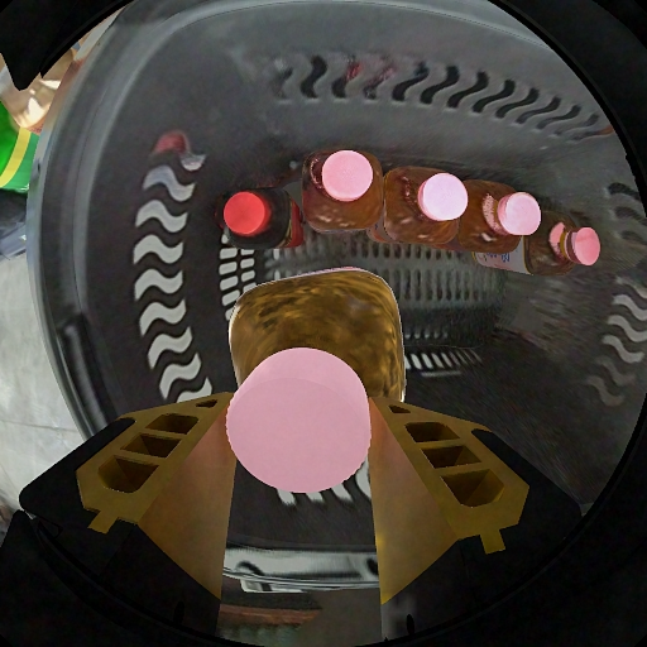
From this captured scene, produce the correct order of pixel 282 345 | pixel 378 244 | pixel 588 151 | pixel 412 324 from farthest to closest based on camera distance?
pixel 412 324, pixel 378 244, pixel 588 151, pixel 282 345

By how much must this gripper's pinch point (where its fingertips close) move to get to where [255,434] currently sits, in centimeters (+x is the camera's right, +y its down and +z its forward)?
(-1.0, 0.1, -2.1)

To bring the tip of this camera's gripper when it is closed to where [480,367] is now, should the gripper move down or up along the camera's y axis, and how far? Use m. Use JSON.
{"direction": "down", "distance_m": 0.038}

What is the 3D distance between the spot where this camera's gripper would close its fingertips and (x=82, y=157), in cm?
16.4

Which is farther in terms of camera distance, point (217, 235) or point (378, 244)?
point (378, 244)

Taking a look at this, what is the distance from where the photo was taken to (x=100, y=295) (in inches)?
5.44

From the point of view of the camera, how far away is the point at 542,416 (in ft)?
0.95

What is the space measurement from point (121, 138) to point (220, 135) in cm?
10.2

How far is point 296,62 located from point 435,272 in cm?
36.7

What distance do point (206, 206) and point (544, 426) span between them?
0.41 meters

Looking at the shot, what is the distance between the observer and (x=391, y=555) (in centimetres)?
6.0

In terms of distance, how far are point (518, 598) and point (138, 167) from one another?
211mm

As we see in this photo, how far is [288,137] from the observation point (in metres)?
0.26

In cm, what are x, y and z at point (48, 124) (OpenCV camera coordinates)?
(-13.8, -10.0, 8.8)

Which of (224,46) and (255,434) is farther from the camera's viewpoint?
(224,46)

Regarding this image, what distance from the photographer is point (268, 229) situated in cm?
24.7

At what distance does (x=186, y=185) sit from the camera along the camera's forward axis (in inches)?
7.96

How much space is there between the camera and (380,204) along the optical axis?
0.27m

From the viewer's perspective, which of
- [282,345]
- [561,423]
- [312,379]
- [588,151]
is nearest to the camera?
[312,379]

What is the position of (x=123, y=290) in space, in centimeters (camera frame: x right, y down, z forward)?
(-12.1, -2.0, 15.9)

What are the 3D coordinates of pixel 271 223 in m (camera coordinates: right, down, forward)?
(-0.044, -0.083, 0.245)

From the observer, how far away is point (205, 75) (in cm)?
13.6

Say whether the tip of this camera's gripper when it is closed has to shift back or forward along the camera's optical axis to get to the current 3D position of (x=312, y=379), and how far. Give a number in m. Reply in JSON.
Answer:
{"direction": "back", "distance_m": 0.025}

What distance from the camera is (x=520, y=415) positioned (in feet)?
0.98

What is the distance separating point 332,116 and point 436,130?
0.10 meters

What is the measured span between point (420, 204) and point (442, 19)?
0.489 feet
